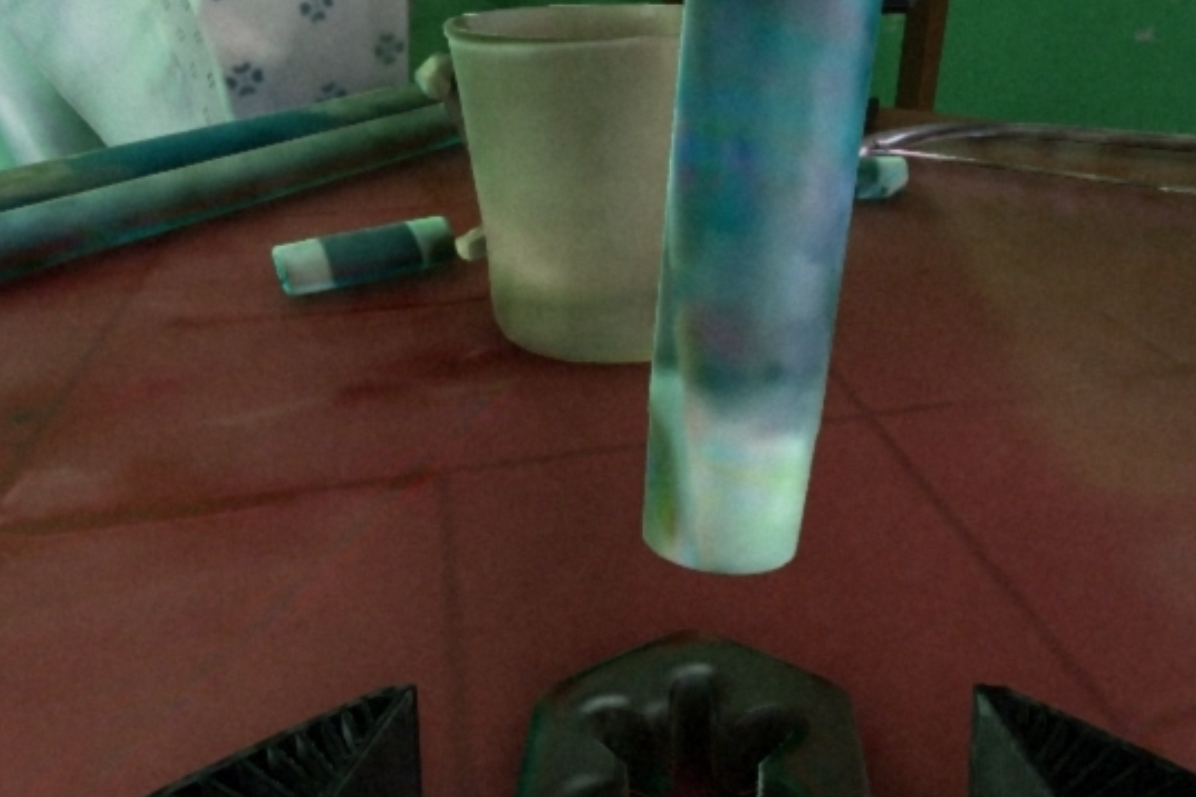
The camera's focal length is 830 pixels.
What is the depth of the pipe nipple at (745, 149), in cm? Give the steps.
Real span ≈ 2.0 cm
Endpoints: (671, 138), (859, 166)
Apparent span = √((859 - 671)² + (166 - 138)²) = 190 px
Depth = focal length · real span / apparent span = 830 · 2.0 / 190 = 8.7 cm
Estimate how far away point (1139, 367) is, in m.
0.286
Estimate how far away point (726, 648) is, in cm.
14.8
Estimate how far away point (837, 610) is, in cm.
18.8
